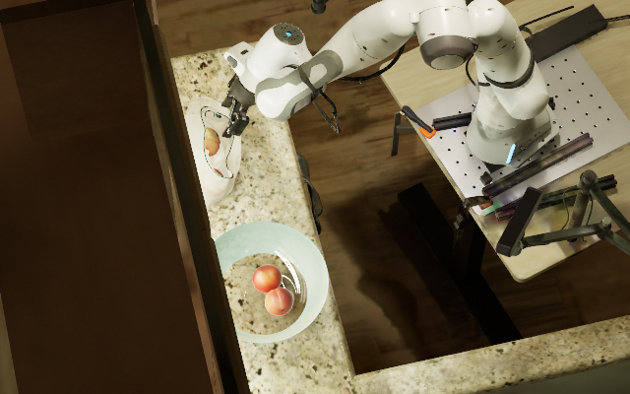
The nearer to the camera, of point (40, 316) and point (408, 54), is point (40, 316).
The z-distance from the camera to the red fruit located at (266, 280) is four hundred eleven centimetres.
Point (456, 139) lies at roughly four hundred forty-one centimetres from the camera.
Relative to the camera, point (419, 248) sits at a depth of five hundred twenty-four centimetres.
